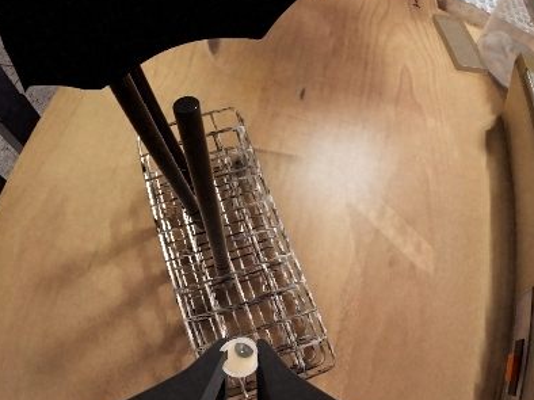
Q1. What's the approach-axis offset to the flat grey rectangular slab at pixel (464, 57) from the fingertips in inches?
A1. 8.5 inches

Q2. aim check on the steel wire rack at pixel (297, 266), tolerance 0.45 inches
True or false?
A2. false

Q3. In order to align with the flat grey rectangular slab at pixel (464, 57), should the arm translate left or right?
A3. right

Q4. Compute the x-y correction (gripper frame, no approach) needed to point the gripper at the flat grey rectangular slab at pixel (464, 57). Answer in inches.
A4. 8.9 inches right, 5.8 inches up

